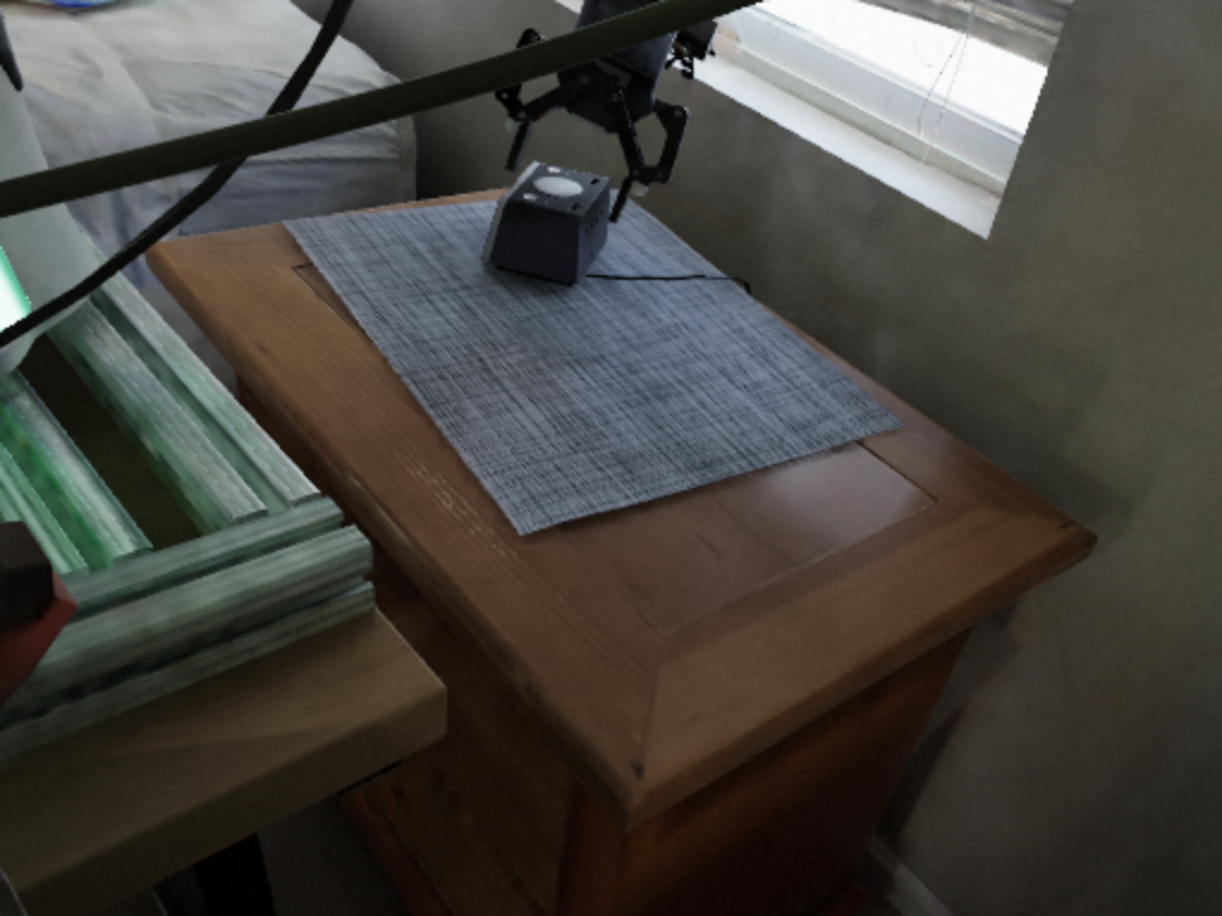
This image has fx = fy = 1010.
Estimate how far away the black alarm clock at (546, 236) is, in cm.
89.6
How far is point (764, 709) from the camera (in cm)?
55.4
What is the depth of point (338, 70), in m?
1.216
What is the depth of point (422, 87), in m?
0.136
